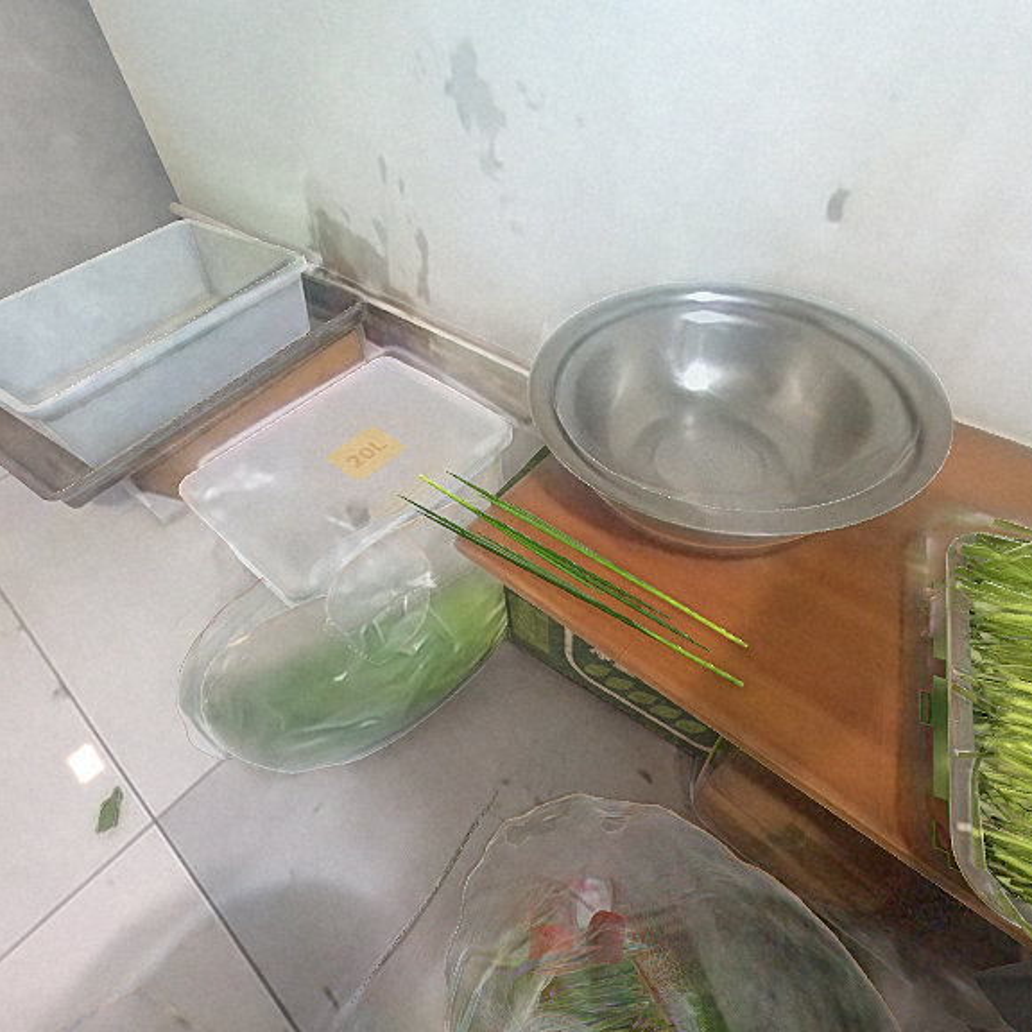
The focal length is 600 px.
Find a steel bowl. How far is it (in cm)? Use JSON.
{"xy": [665, 395], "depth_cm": 65.7}
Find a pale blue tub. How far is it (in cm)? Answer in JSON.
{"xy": [81, 389], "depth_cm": 81.8}
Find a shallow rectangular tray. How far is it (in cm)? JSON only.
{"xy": [70, 473], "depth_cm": 91.1}
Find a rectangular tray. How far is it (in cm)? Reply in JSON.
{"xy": [964, 851], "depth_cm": 32.2}
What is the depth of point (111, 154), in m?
1.376
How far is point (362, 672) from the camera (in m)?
0.676
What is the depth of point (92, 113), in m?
1.317
